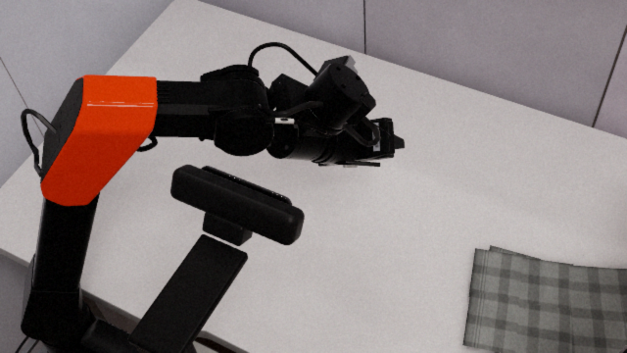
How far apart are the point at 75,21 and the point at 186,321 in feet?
2.538

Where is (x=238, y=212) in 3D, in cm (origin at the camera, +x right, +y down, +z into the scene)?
(-6.4, 3.1, 65.5)

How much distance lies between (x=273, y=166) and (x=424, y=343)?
0.376 m

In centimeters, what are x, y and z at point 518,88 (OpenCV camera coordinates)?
(33.3, -14.2, 124.1)

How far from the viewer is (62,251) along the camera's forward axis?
929 mm

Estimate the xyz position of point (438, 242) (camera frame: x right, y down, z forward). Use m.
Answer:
(0.182, 0.096, 1.114)

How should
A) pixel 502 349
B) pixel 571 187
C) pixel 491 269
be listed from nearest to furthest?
pixel 502 349
pixel 491 269
pixel 571 187

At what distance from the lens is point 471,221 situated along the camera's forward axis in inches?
44.58

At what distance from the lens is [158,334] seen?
0.641 m

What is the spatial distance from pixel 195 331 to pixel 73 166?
10.42 inches

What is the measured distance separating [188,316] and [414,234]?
21.29 inches

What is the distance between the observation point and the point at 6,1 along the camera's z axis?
3.650 feet

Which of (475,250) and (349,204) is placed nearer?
(475,250)

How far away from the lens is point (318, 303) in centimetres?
106.9

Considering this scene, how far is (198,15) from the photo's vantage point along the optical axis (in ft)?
4.752

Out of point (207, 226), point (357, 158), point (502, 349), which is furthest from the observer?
point (502, 349)

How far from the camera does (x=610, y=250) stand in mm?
1087

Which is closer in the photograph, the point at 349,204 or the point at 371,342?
the point at 371,342

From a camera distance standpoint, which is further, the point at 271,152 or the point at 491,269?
the point at 491,269

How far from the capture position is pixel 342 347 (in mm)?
1027

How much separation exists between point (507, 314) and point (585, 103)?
0.380 metres

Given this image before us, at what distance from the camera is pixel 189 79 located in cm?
134.7

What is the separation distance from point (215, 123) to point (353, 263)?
381 millimetres
